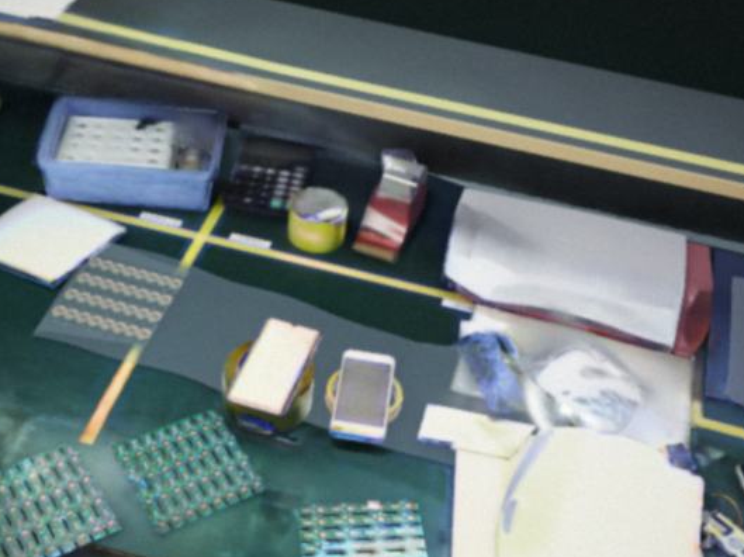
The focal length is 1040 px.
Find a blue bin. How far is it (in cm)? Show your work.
Location: (87, 182)
Edge pixels: (36, 145), (220, 161)
Size in pixels = sqrt((220 - 36)**2 + (161 - 145)**2) = 185 px
Real size ~ 26.2 cm
Depth = focal length * real size / size in pixels = 1040 * 26.2 / 185 = 147.3 cm
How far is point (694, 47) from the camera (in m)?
2.074
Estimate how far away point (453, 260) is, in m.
1.491
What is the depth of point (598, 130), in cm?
153.6
